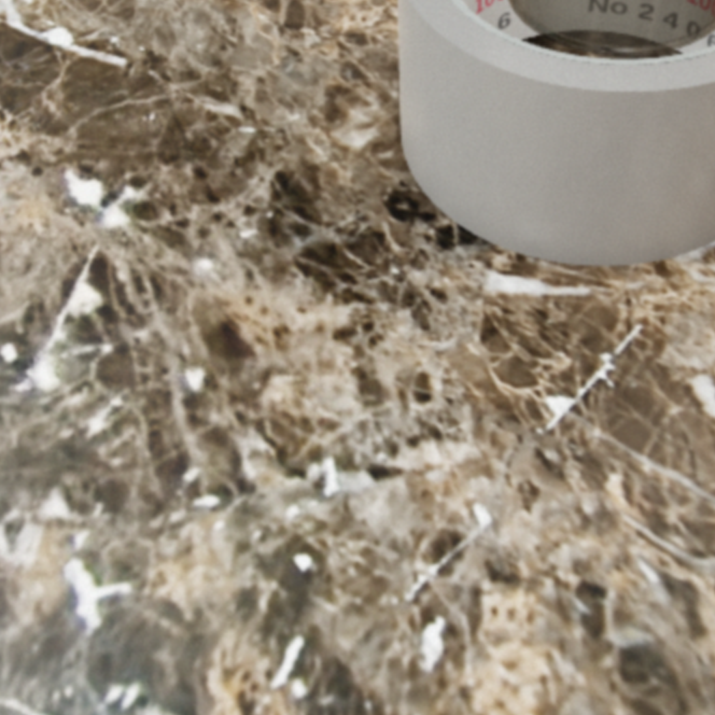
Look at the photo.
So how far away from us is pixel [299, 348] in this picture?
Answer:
266 millimeters.
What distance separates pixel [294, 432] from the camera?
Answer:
252 millimeters.
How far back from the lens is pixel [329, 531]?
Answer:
237 millimeters.
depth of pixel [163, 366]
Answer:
264 millimeters.
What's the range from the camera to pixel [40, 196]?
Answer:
299 millimeters.
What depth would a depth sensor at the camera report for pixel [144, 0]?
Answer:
347 millimeters.
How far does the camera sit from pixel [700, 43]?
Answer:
313 millimeters.
